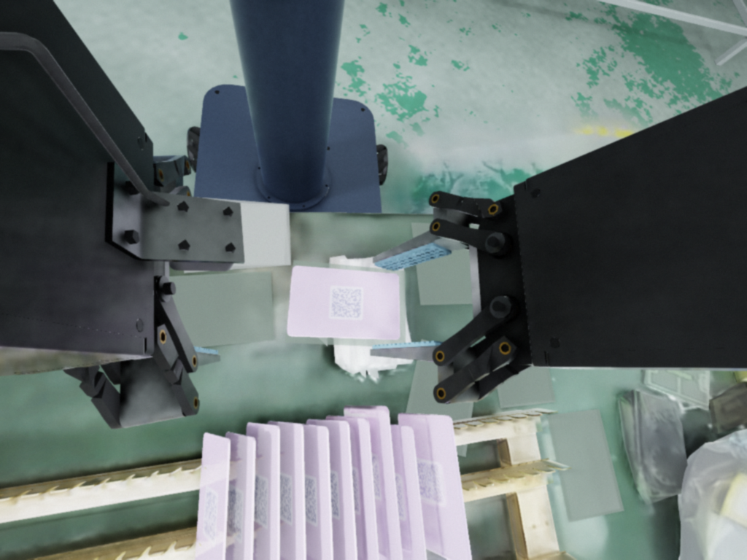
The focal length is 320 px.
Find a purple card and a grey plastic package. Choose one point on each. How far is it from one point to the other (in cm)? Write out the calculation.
Purple card: pixel (333, 304), depth ≈ 24.3 cm
Grey plastic package: pixel (648, 448), depth ≈ 31.7 cm
Offset in the image plane ≈ 34.0 cm
Depth offset = 31.7 - 24.3 = 7.4 cm
Total distance = sqrt(offset in the image plane^2 + depth offset^2) = sqrt(34.0^2 + 7.4^2) = 34.8 cm
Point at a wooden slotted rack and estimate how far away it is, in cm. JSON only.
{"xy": [532, 510], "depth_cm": 26.9}
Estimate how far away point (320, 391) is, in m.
0.28
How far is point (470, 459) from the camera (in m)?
0.29
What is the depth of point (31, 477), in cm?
22.1
